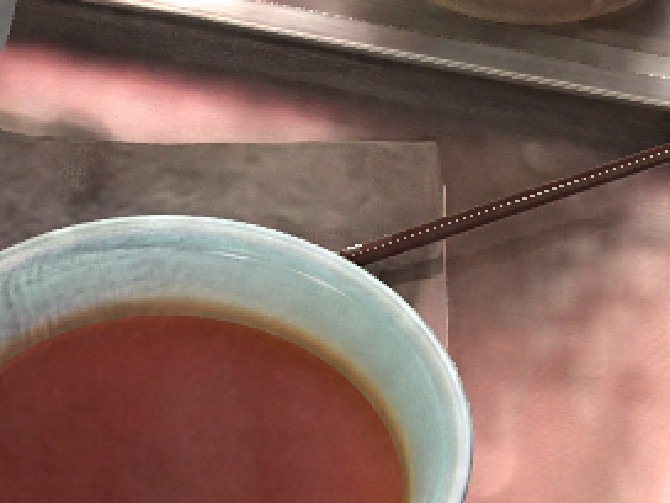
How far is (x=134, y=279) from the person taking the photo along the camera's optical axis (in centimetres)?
157.6

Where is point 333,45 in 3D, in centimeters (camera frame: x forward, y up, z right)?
(169.3, 6.7, 0.0)

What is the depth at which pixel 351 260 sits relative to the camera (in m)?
1.622

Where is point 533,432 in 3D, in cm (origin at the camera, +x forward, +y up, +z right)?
(159.8, -5.6, 6.1)

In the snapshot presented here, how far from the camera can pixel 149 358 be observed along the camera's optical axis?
61.73 inches

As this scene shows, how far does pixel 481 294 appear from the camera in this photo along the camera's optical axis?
163.8cm

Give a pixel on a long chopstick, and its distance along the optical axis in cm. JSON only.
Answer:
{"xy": [395, 245], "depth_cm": 162.6}

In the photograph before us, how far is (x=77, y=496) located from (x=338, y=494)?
0.252ft

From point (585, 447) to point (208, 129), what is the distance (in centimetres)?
17.9

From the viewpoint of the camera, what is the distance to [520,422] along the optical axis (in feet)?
5.251

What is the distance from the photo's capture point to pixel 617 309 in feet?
5.367

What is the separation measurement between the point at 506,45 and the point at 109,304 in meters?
0.204

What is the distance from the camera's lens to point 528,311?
1634 mm

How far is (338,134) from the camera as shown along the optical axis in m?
1.686
